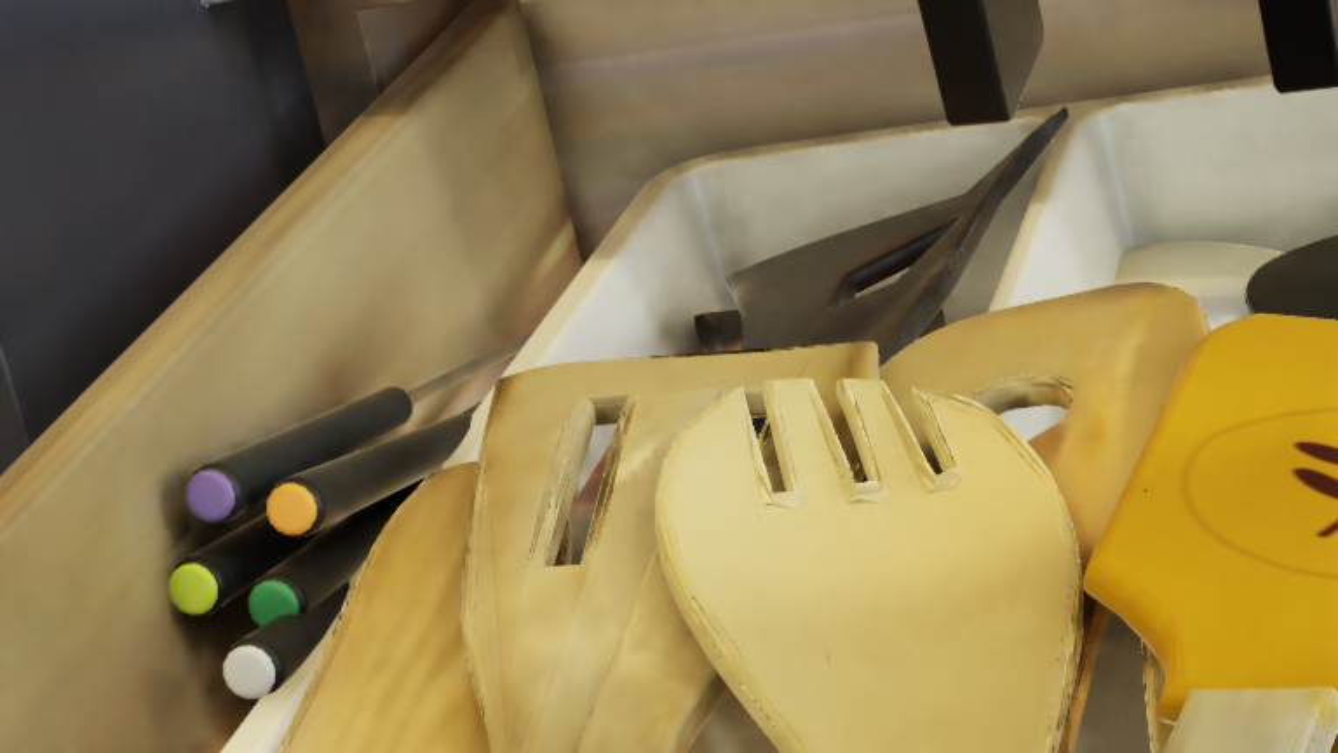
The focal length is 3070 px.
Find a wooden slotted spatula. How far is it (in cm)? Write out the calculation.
Position in the image: (858, 640)
Opposite edges: (662, 565), (1081, 565)
Apparent span = 1081 − 662 = 419 px
True span ≈ 6.1 cm
Depth = focal length × true span / apparent span = 3070 × 6.1 / 419 = 44.7 cm
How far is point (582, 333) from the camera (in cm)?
61.9
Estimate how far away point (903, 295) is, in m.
0.57
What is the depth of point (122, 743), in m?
0.49
